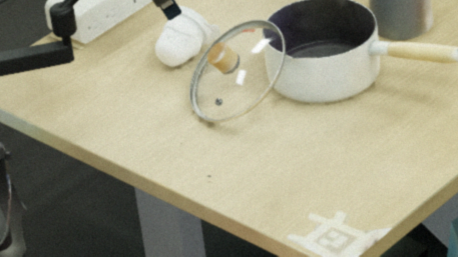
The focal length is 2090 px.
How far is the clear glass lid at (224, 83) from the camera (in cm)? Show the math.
Actual span ≈ 16.8 cm
Edge pixels: (195, 113), (279, 30)
Span in pixels = √((279 - 195)² + (113 - 30)²) = 118 px
Distance from the camera = focal length × actual span / span in pixels = 2090 × 16.8 / 118 = 297.6 cm
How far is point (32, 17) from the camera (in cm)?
470.0
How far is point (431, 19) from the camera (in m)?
3.080
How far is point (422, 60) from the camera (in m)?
2.893
